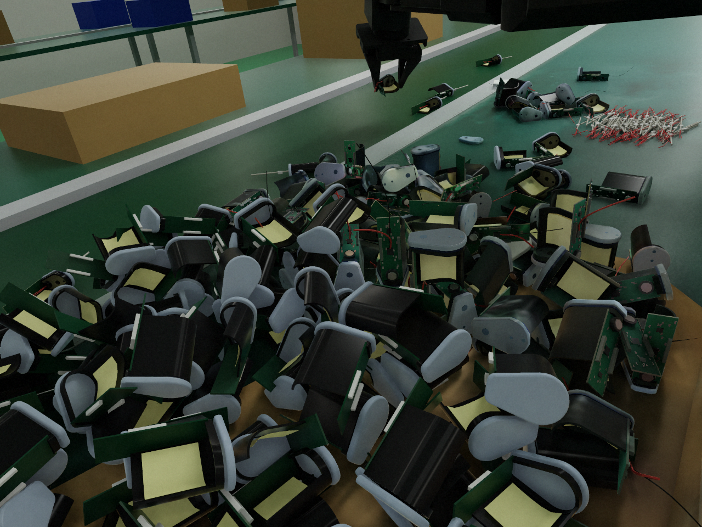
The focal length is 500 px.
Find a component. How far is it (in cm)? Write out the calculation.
Pixel: (436, 246)
Opposite edges: (408, 257), (464, 258)
Size in the image = sqrt((464 - 408)^2 + (258 - 257)^2) = 56 px
Actual size ≈ 3.6 cm
Distance = focal length * actual size / size in the image = 500 * 3.6 / 56 = 32.1 cm
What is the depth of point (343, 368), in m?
0.26
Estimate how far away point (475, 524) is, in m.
0.22
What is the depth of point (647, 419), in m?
0.28
